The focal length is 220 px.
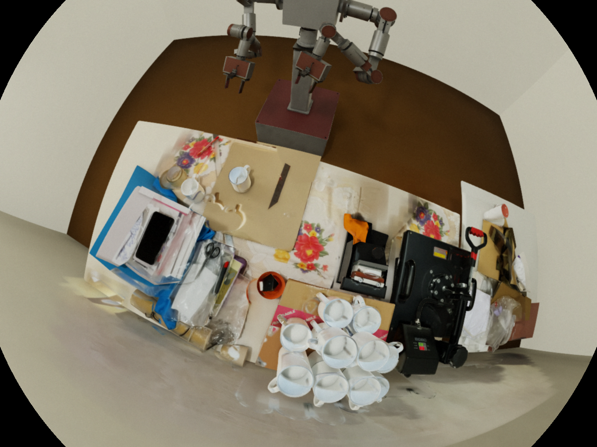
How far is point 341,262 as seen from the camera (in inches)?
35.31

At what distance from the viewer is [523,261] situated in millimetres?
850

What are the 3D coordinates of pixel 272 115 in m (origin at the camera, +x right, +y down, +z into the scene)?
(-0.207, -0.847, 1.598)

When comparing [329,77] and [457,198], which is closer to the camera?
[457,198]

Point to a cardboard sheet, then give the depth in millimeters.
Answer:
[241,209], 932 millimeters

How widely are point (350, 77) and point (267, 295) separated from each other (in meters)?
2.55

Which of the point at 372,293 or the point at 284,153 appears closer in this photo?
the point at 372,293

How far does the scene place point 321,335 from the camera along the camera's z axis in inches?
19.16

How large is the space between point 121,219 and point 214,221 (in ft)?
1.31

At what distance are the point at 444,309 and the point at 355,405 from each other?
582 millimetres

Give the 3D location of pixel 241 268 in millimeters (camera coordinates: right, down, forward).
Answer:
(-223, 179, 846)

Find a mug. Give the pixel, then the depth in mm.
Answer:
(236, 178), 953 mm

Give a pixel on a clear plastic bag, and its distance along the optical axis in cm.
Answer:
(190, 309), 73.5 cm

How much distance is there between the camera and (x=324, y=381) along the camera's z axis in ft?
1.57

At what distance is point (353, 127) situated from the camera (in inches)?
78.63

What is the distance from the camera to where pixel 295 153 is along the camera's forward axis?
3.328 ft

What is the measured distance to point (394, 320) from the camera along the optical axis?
2.334ft

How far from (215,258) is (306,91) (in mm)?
1289

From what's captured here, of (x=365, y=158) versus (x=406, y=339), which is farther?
(x=365, y=158)

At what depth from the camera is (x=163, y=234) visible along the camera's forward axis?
2.074 ft
